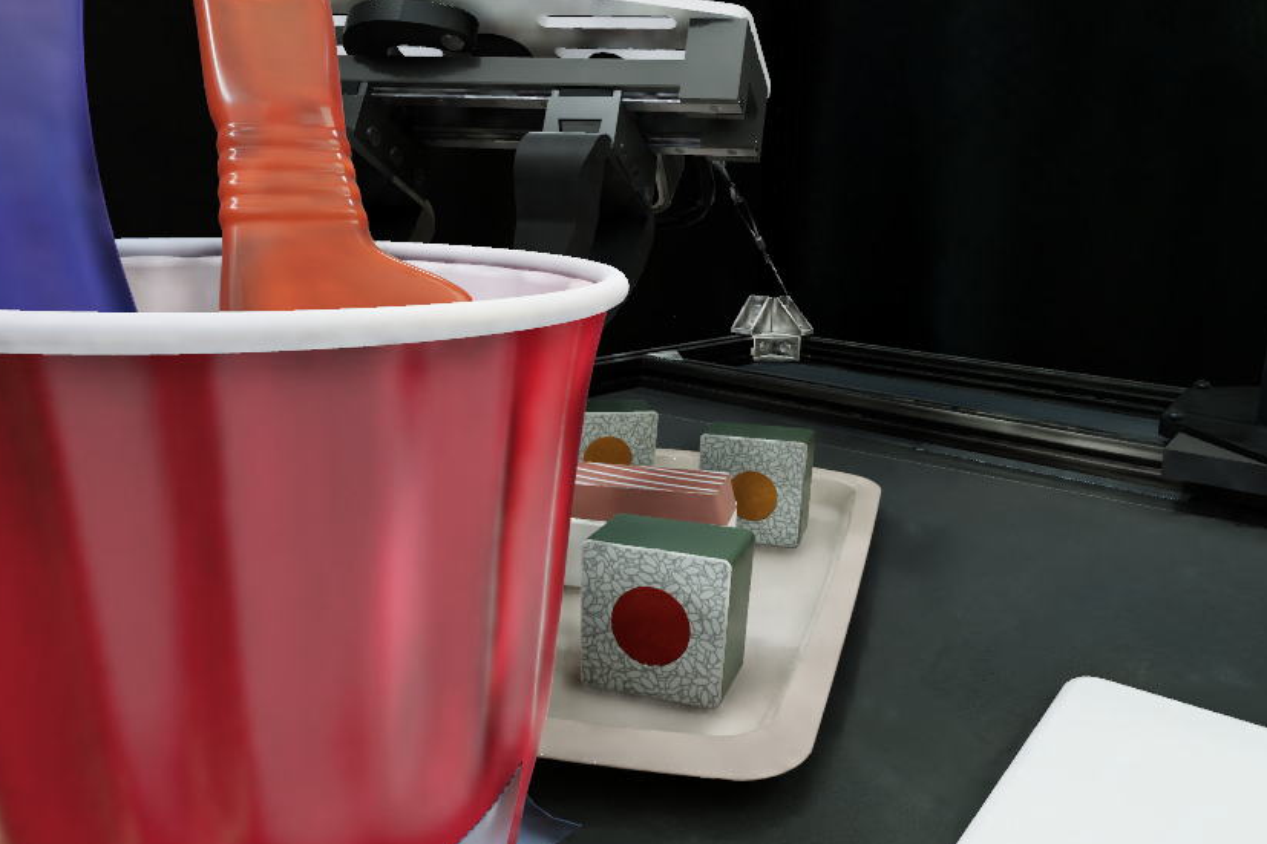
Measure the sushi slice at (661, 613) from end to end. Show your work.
Real size ≈ 4.2 cm
Edges: (651, 698), (673, 519)
Size in pixels = sqrt((673 - 651)^2 + (698 - 519)^2) = 180 px
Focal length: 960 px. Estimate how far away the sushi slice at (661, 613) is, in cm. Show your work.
Distance from the camera = focal length * real size / size in pixels = 960 * 4.2 / 180 = 22.4 cm
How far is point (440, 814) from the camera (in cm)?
11.8
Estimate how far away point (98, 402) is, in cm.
8.8
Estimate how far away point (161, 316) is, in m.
0.085
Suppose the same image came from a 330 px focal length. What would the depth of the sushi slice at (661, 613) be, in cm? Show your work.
Distance from the camera = focal length * real size / size in pixels = 330 * 4.2 / 180 = 7.7 cm
